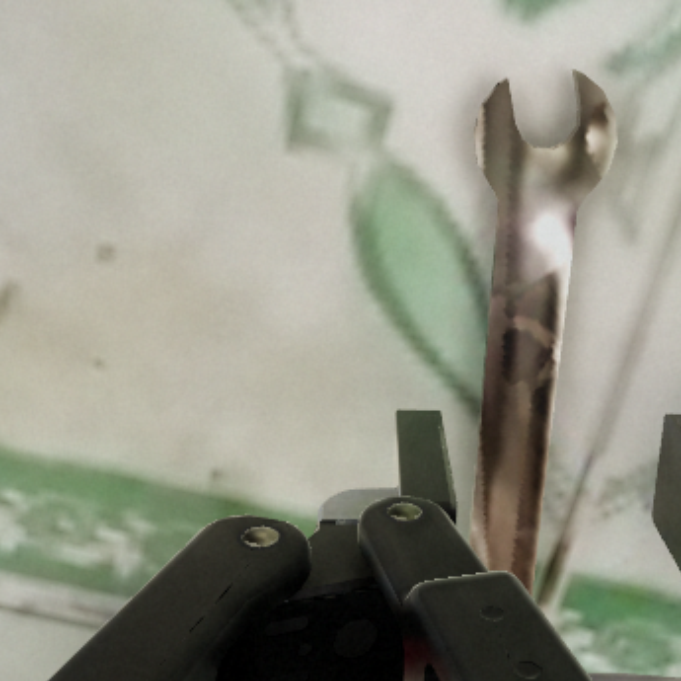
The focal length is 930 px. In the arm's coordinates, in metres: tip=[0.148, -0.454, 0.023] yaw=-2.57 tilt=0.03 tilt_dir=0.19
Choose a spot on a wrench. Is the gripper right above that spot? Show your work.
Wrench: at (539, 226)
Where the gripper would land: (526, 402)
Error right in the image ≈ 0.000 m
Error up in the image ≈ 0.038 m
Image right, in the arm's axes = (cos(yaw), sin(yaw)) = (cos(-2.57), sin(-2.57)) = (-0.841, -0.541)
Image up, in the arm's axes = (-sin(yaw), cos(yaw)) = (0.541, -0.841)
Move = error right × image right + error up × image up = 0.000 × (-0.841, -0.541) + 0.038 × (0.541, -0.841) = (0.021, -0.032) m
New position = tip + move = (0.148, -0.454) + (0.021, -0.032) = (0.169, -0.486) m
Distance to move = √(0.021² + (-0.032)²) = 0.038 m
Lined up (within 0.02 m)? 0.038 ≥ 0.02, so no
